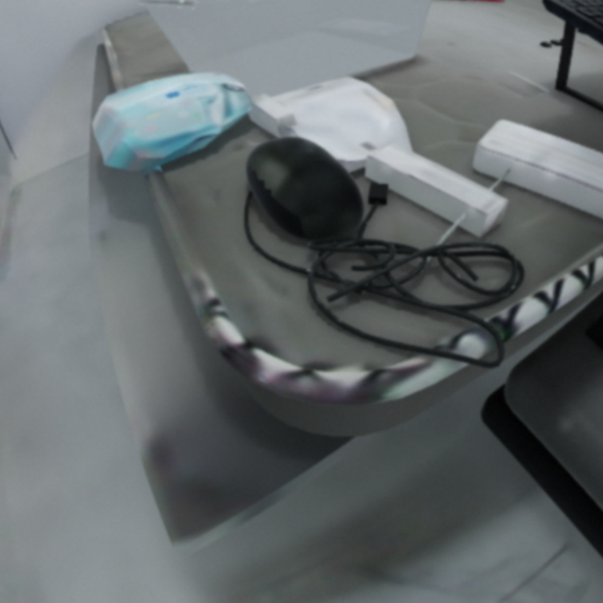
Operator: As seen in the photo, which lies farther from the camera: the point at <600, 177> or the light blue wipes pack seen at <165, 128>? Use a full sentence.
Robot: Checking the point at <600, 177> against the light blue wipes pack seen at <165, 128>, the farther from the camera turns out to be the light blue wipes pack seen at <165, 128>.
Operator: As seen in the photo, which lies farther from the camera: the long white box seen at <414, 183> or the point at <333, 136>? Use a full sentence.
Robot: Checking the long white box seen at <414, 183> against the point at <333, 136>, the farther from the camera turns out to be the point at <333, 136>.
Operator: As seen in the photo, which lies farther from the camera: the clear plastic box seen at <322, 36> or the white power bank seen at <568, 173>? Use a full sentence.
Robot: Checking the clear plastic box seen at <322, 36> against the white power bank seen at <568, 173>, the farther from the camera turns out to be the clear plastic box.
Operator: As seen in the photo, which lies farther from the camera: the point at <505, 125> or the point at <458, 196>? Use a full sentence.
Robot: Checking the point at <505, 125> against the point at <458, 196>, the farther from the camera turns out to be the point at <505, 125>.
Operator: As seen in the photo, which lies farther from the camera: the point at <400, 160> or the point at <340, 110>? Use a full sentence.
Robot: Checking the point at <400, 160> against the point at <340, 110>, the farther from the camera turns out to be the point at <340, 110>.
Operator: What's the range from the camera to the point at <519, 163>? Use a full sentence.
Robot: Looking through the camera, the point at <519, 163> is about 0.305 m away.
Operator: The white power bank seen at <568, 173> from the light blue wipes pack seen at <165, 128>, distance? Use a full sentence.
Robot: Going straight from the white power bank seen at <568, 173> to the light blue wipes pack seen at <165, 128> covers 0.358 m.
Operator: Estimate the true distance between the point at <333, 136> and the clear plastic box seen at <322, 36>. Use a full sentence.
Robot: From the point at <333, 136> to the clear plastic box seen at <322, 36> it is 0.161 m.
